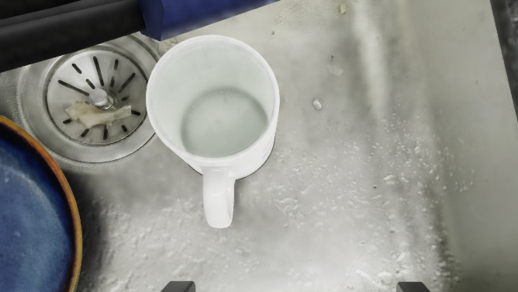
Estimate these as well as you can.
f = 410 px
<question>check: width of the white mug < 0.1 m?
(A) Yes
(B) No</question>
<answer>A</answer>
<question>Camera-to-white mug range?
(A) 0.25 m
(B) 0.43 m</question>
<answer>A</answer>
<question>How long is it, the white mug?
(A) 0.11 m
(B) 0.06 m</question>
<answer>A</answer>
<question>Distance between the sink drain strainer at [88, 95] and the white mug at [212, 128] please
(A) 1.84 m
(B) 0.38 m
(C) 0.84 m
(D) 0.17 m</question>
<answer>D</answer>
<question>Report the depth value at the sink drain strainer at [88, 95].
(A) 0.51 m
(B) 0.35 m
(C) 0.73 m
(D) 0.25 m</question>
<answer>B</answer>
